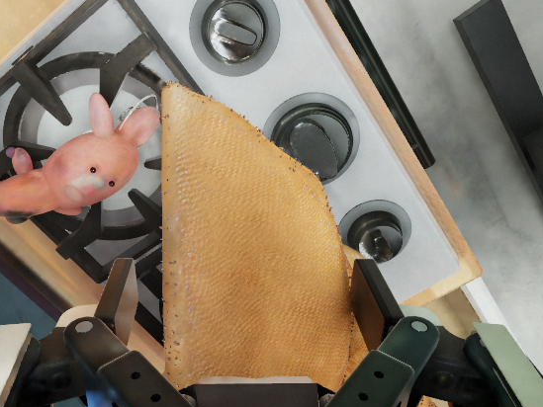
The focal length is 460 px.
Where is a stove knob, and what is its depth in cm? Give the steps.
Location: (244, 17)
Opposite edges: (200, 29), (269, 29)
Span in pixels = 269 - 200 = 69 px
Actual span: about 3.7 cm
Distance from the camera = focal length * actual span / span in pixels = 460 * 3.7 / 69 = 24.7 cm
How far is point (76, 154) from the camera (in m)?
0.24
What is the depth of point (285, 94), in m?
0.27
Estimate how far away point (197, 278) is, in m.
0.17
